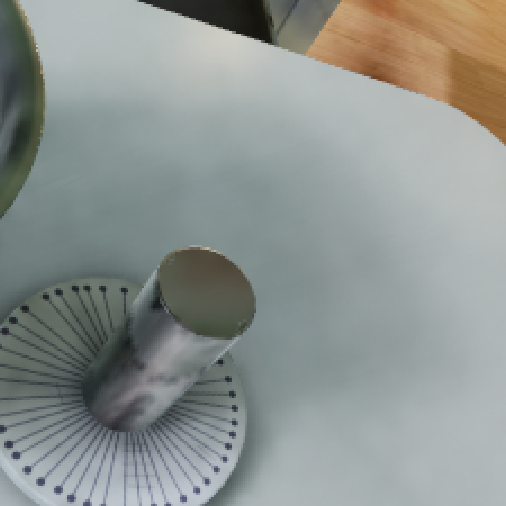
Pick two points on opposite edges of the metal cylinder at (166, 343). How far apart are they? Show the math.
Actual span ≈ 3.0 cm
Opposite edges: (130, 307), (199, 376)
Apparent span = √((199 - 130)² + (376 - 307)²) = 98 px
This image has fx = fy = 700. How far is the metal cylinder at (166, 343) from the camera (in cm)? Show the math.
Distance from the camera = focal length × actual span / apparent span = 700 × 3.0 / 98 = 21.4 cm
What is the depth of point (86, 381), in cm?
25.6
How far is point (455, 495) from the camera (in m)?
0.351
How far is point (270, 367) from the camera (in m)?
0.324
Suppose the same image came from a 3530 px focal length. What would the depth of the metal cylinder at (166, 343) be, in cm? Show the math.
Distance from the camera = focal length × actual span / apparent span = 3530 × 3.0 / 98 = 108.1 cm
